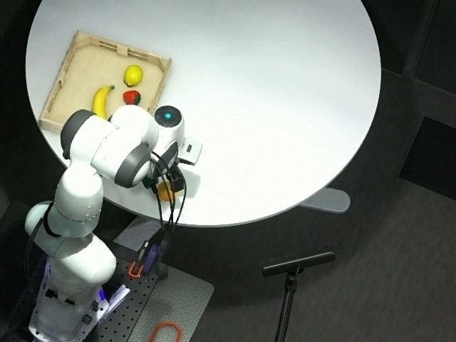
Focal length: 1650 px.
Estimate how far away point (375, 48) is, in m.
4.721
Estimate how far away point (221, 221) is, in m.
4.465
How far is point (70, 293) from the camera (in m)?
4.120
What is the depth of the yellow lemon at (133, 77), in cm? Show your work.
Physical size ≈ 5.6 cm
Edge pixels: (133, 65), (133, 85)
Apparent size = 85 − 65 = 20 px
Depth = focal length × physical size / apparent size = 1650 × 5.6 / 20 = 462.0 cm
